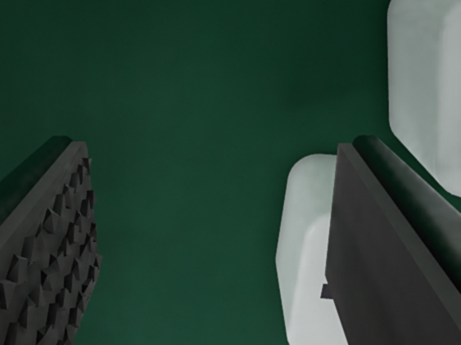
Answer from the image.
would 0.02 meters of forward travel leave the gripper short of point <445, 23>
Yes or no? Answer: yes
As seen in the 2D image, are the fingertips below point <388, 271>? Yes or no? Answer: no
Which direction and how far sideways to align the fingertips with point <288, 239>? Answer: 2.2 centimeters right
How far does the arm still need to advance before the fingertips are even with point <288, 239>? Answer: 5.8 centimeters
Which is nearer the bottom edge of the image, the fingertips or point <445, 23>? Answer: the fingertips
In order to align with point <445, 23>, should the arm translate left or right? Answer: right
